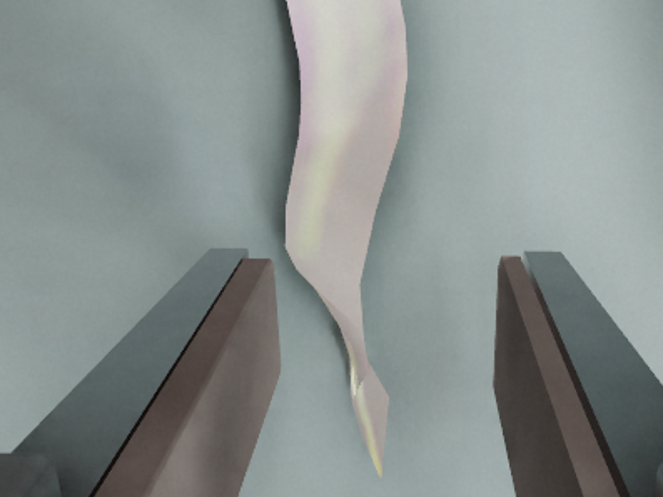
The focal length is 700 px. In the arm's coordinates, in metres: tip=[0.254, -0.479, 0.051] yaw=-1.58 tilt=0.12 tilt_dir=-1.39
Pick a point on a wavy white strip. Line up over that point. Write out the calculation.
Wavy white strip: pixel (334, 160)
Spot straight below the gripper: (369, 241)
Offset right in the image ≈ -0.005 m
Offset up in the image ≈ 0.014 m
Image right, in the arm's axes = (cos(yaw), sin(yaw)) = (cos(-1.58), sin(-1.58)) = (-0.009, -1.000)
Image up, in the arm's axes = (-sin(yaw), cos(yaw)) = (1.000, -0.009)
Move = offset right × image right + offset up × image up = -0.005 × (-0.009, -1.000) + 0.014 × (1.000, -0.009) = (0.014, 0.005) m
Goal = tip + move = (0.254, -0.479) + (0.014, 0.005) = (0.268, -0.474) m
Length of the move = √(0.014² + 0.005²) = 0.015 m
Lined up already (within 0.02 m)? 0.015 < 0.02, so yes
